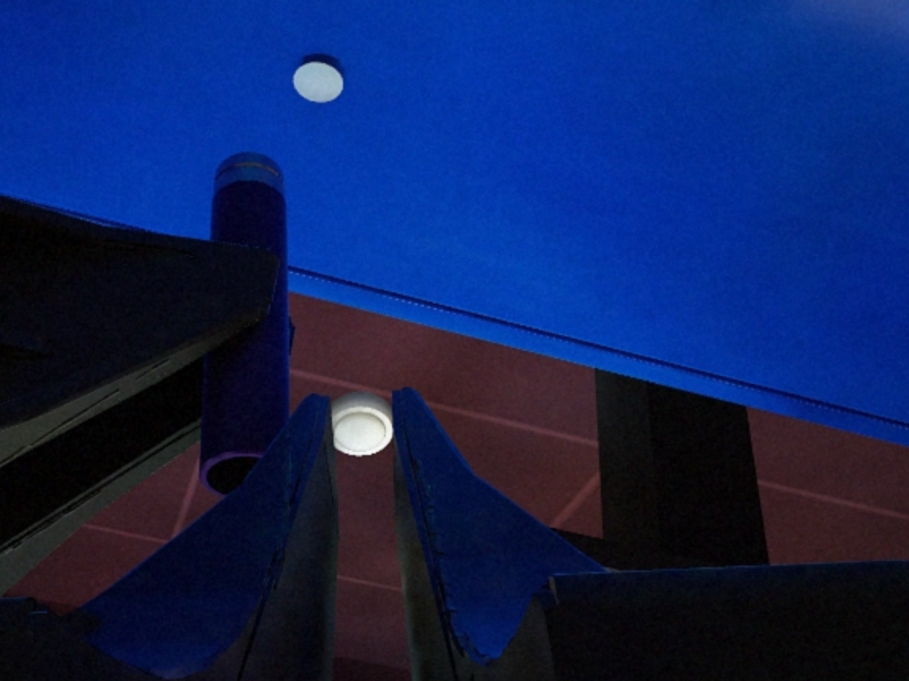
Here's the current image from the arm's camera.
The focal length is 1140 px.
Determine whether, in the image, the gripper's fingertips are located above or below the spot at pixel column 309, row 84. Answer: Below.
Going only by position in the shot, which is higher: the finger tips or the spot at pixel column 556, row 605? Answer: The finger tips.
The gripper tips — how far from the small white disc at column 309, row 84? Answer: 146 millimetres.
